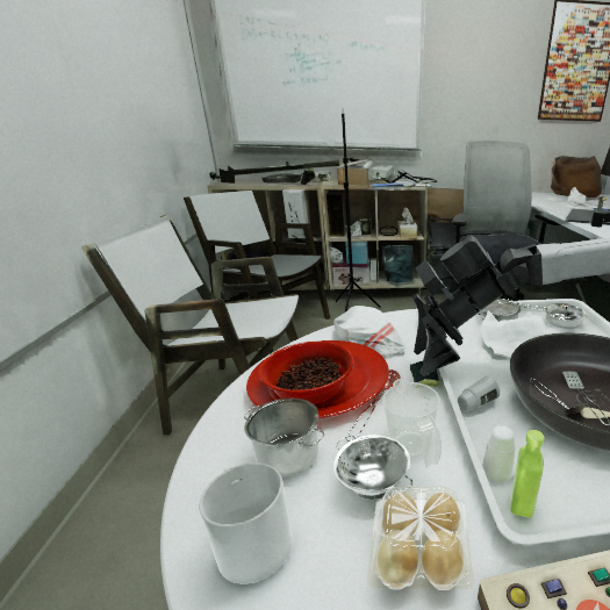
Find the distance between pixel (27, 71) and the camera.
approximately 59.6 inches

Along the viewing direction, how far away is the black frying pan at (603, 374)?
approximately 24.7 inches

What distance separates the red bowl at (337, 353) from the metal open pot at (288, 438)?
approximately 7.7 inches

